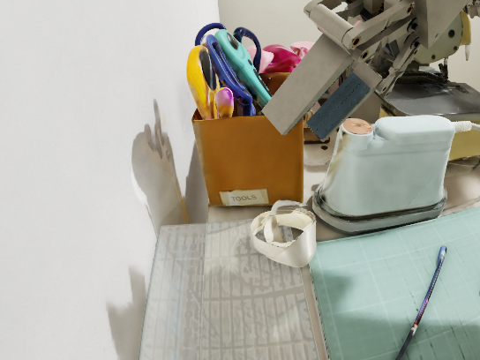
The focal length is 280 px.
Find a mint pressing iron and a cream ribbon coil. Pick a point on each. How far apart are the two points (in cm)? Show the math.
Mint pressing iron: pixel (401, 148), depth ≈ 26.0 cm
Cream ribbon coil: pixel (297, 250), depth ≈ 26.1 cm
Difference in the image plane ≈ 14.7 cm
Depth difference = 26.1 - 26.0 = 0.1 cm
Distance = sqrt(difference in the image plane^2 + depth difference^2) = sqrt(14.7^2 + 0.1^2) = 14.7 cm
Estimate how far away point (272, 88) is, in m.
0.385
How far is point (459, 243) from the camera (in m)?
0.252
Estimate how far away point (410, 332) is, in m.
0.182
